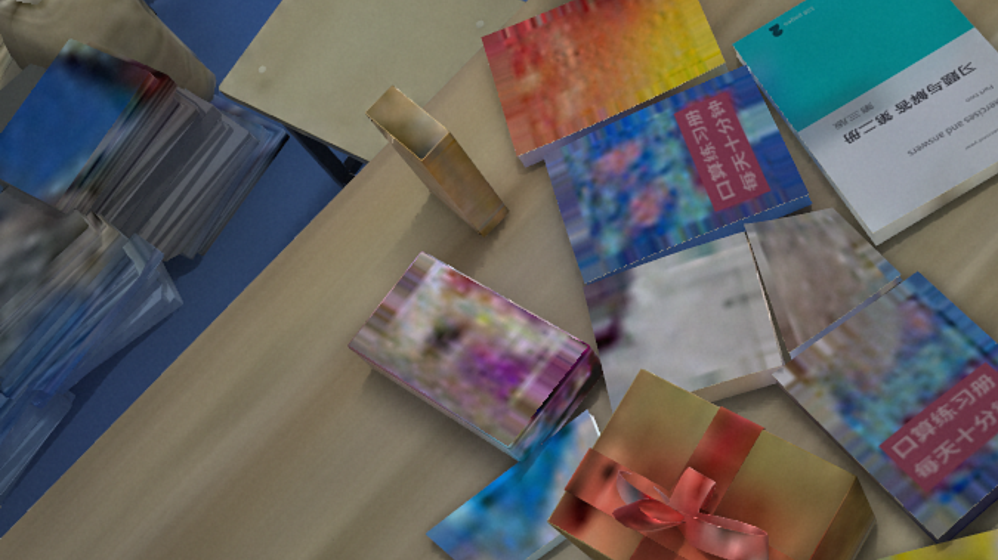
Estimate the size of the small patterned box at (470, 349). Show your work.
True size: about 21.1 cm
Opposite edges: (386, 296), (572, 414)
Size in pixels = sqrt((572 - 386)^2 + (414 - 296)^2) = 220 px
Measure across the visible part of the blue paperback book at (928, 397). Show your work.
True size: about 15.5 cm
Opposite edges: (860, 466), (990, 337)
Size in pixels = sqrt((990 - 860)^2 + (466 - 337)^2) = 183 px
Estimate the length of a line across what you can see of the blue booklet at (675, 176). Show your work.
True size: about 21.6 cm
Opposite edges: (563, 223), (780, 133)
Size in pixels = sqrt((780 - 563)^2 + (223 - 133)^2) = 235 px
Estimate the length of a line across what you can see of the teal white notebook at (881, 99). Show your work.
True size: about 19.1 cm
Opposite edges: (808, 154), (977, 30)
Size in pixels = sqrt((977 - 808)^2 + (154 - 30)^2) = 210 px
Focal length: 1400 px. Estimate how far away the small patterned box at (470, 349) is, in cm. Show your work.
Depth = focal length * true size / size in pixels = 1400 * 21.1 / 220 = 134.3 cm
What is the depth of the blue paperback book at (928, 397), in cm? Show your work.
Depth = focal length * true size / size in pixels = 1400 * 15.5 / 183 = 118.6 cm
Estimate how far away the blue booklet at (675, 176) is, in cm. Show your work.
Depth = focal length * true size / size in pixels = 1400 * 21.6 / 235 = 128.7 cm
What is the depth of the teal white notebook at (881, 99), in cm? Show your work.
Depth = focal length * true size / size in pixels = 1400 * 19.1 / 210 = 127.3 cm
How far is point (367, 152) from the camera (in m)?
1.813
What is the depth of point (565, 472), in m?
1.220
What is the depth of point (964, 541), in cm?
108.9
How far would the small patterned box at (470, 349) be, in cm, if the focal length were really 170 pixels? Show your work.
Depth = focal length * true size / size in pixels = 170 * 21.1 / 220 = 16.3 cm
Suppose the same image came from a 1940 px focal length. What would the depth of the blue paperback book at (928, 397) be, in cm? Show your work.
Depth = focal length * true size / size in pixels = 1940 * 15.5 / 183 = 164.3 cm
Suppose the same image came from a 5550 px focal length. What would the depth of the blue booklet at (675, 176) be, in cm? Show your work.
Depth = focal length * true size / size in pixels = 5550 * 21.6 / 235 = 510.1 cm
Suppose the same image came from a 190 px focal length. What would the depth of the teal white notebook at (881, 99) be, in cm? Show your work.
Depth = focal length * true size / size in pixels = 190 * 19.1 / 210 = 17.3 cm
